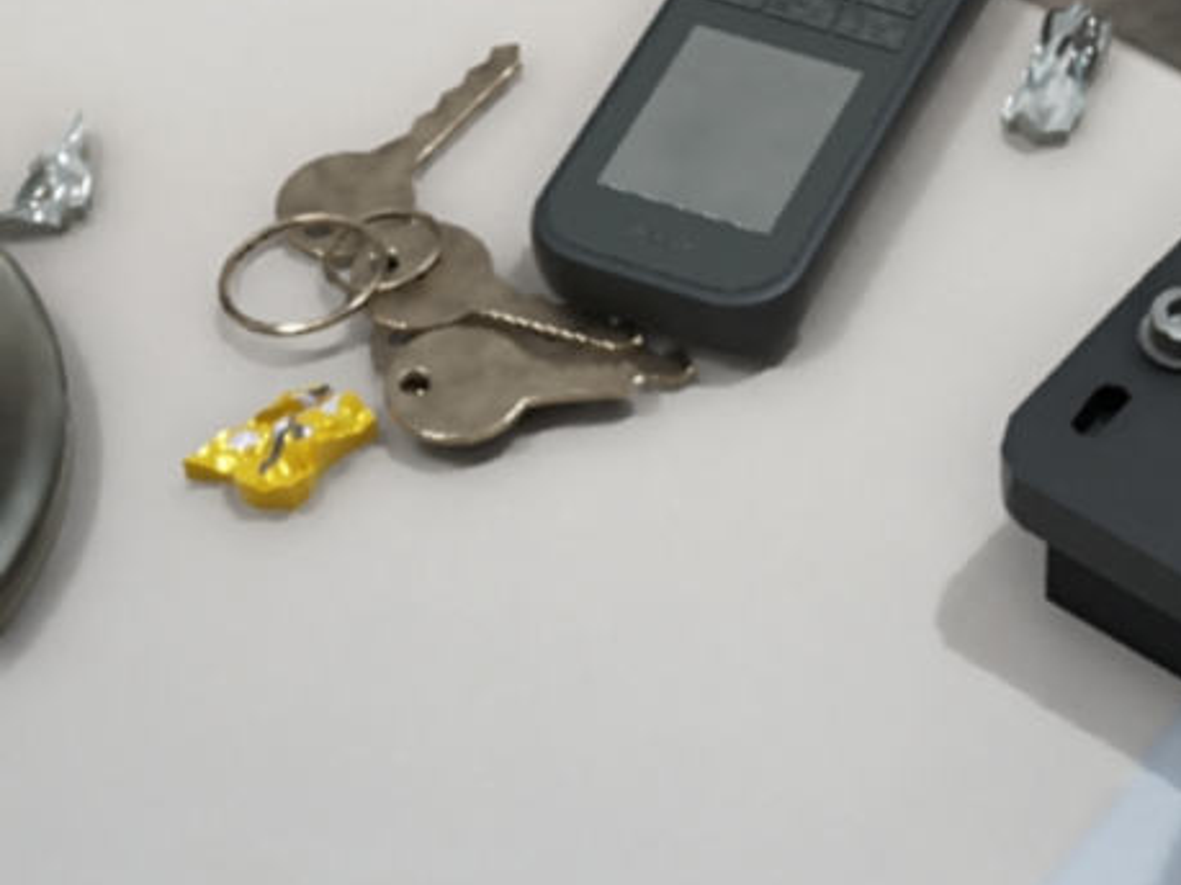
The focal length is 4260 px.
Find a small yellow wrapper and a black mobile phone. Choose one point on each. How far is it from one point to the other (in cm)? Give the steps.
Small yellow wrapper: pixel (279, 472), depth ≈ 63.2 cm
Black mobile phone: pixel (811, 132), depth ≈ 66.1 cm
Gap in the image plane ≈ 9.4 cm
Depth gap = 66.1 − 63.2 = 2.9 cm
Total distance = √(gap in the image plane² + depth gap²) = √(9.4² + 2.9²) = 9.8 cm
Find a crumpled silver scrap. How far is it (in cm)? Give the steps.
Position in the image: (52, 183)
Opposite edges: (30, 164), (87, 215)
Apparent span = √((87 − 30)² + (215 − 164)²) = 76 px
Physical span ≈ 1.3 cm
Depth = focal length × physical span / apparent span = 4260 × 1.3 / 76 = 72.9 cm
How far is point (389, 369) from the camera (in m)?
0.642
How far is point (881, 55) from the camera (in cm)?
67.2
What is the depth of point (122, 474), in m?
0.638
